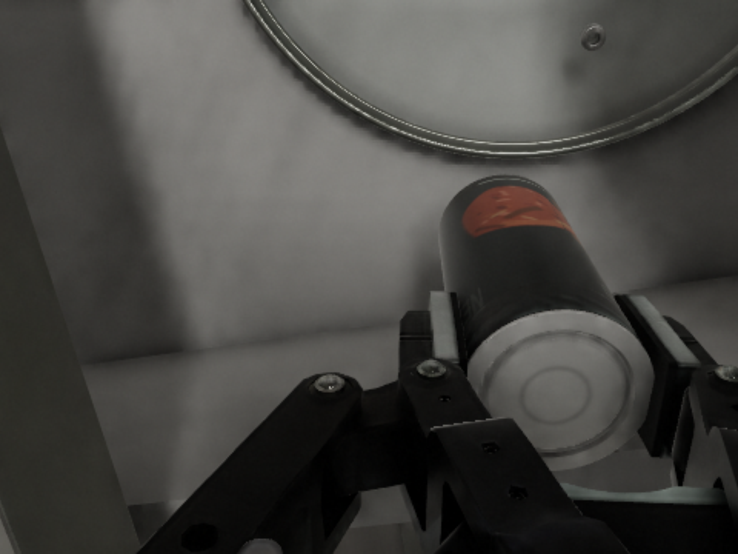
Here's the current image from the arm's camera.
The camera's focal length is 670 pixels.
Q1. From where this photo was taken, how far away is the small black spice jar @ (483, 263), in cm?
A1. 16.0 cm

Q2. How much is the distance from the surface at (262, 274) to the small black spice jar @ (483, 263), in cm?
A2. 16.6 cm

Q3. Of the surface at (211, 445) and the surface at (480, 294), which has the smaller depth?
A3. The surface at (480, 294)

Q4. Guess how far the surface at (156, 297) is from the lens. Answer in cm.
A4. 31.5 cm

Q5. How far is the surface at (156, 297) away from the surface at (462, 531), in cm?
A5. 25.4 cm

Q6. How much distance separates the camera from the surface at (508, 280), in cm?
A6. 14.6 cm

